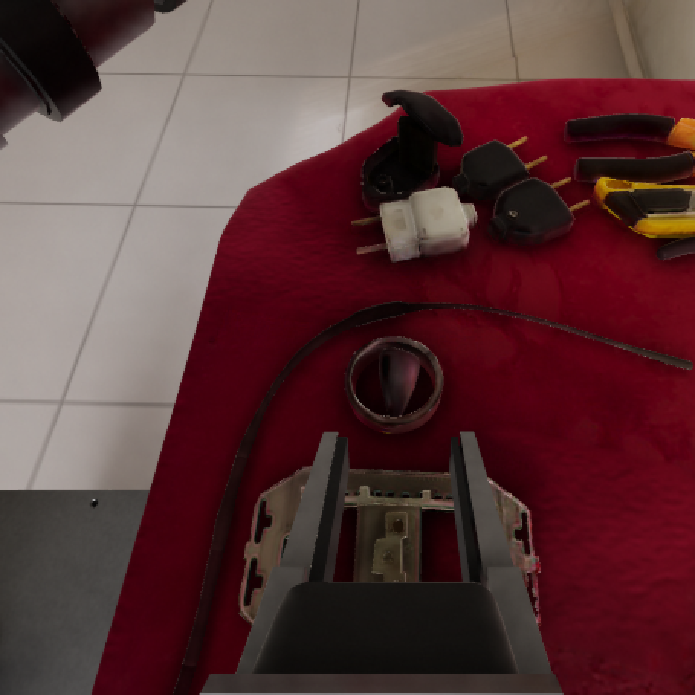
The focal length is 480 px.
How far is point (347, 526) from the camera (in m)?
0.203
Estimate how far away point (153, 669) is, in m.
0.180
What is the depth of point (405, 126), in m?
0.267
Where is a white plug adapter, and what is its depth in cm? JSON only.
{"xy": [426, 216], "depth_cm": 26.0}
